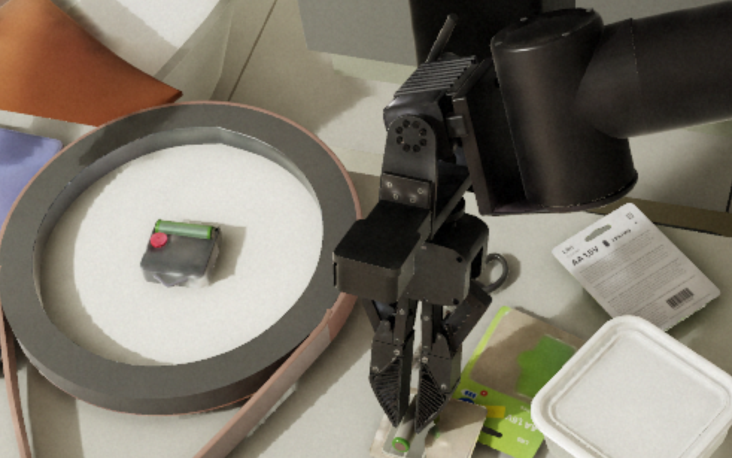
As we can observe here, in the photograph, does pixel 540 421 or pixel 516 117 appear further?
pixel 540 421

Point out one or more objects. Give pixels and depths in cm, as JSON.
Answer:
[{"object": "round disc", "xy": [58, 236], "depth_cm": 140.2}, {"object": "battery packet", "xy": [653, 275], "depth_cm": 130.8}]

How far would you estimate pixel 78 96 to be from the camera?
2.407m

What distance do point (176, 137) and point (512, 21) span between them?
454mm

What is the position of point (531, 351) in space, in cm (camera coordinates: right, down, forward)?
(13.1, 9.6, 129.0)

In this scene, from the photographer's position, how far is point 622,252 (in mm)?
1324

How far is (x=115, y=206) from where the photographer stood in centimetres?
141.5

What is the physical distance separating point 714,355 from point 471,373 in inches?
7.48

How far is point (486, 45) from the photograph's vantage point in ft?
5.805

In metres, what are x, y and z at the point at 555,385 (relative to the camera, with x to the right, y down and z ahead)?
(0.140, 0.116, 1.210)

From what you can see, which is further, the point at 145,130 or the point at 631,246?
the point at 145,130

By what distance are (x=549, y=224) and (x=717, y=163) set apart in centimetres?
140.2

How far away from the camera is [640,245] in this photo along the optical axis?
132.7 centimetres

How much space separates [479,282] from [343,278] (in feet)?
0.986

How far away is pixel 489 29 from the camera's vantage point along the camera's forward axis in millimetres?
1747

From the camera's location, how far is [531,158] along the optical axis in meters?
1.076

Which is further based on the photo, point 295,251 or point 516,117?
point 295,251

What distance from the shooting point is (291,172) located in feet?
4.633
